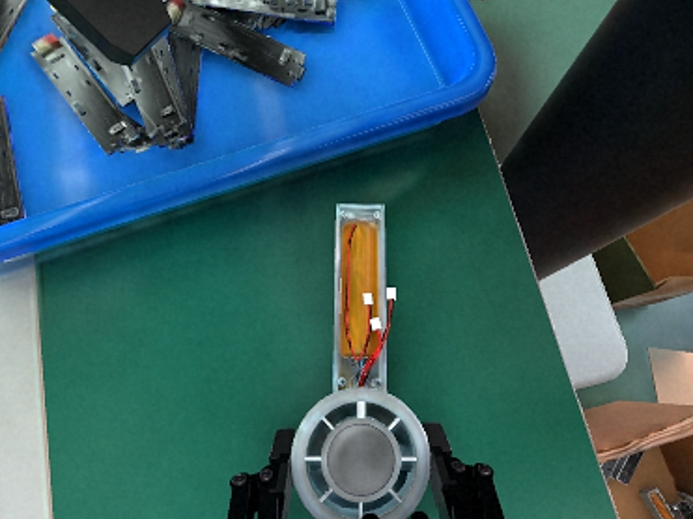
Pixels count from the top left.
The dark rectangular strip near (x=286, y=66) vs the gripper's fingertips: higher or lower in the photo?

In the photo, the dark rectangular strip near (x=286, y=66) appears higher than the gripper's fingertips.

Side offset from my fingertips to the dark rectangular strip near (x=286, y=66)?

Maybe 4.0 cm left.

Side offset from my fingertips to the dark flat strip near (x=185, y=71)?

Maybe 10.4 cm left.

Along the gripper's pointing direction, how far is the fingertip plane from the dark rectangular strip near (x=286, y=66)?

14.2 cm.

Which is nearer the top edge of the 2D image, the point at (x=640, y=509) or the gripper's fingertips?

The gripper's fingertips are nearer the top of the 2D image than the point at (x=640, y=509).

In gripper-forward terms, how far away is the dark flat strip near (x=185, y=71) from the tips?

Looks like 14.5 cm.

